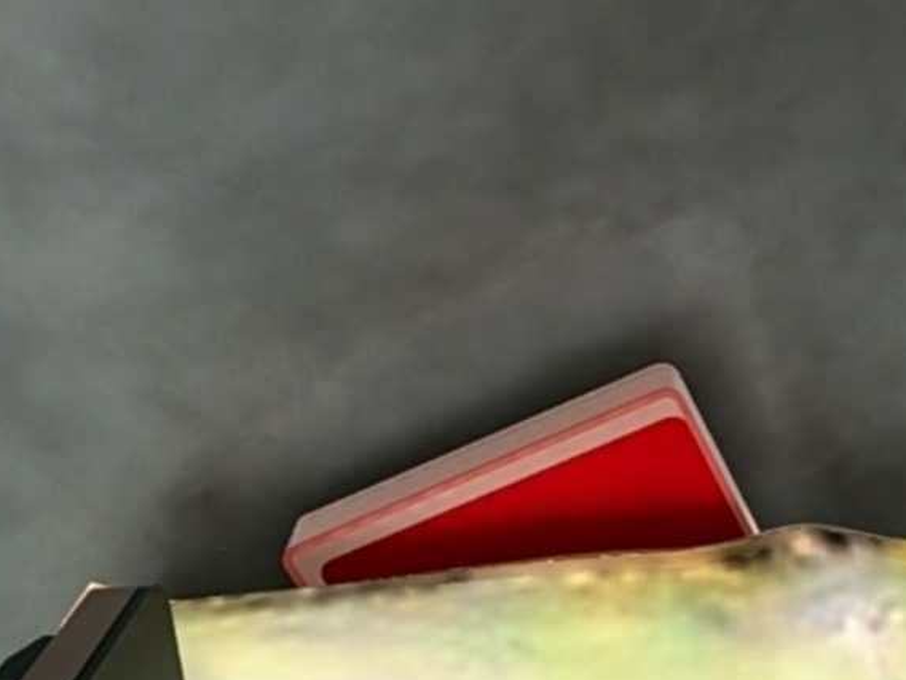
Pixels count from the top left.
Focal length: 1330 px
Depth-wise, along the approach, the spot at column 729, row 21 lies in front of the fingers by 9 centimetres.
Measured sideways from the fingers, the position of the spot at column 399, row 179 is 3 centimetres left.
Looking through the wrist camera, the vertical separation between the gripper's forward line and the spot at column 729, row 21 is 6 centimetres up.
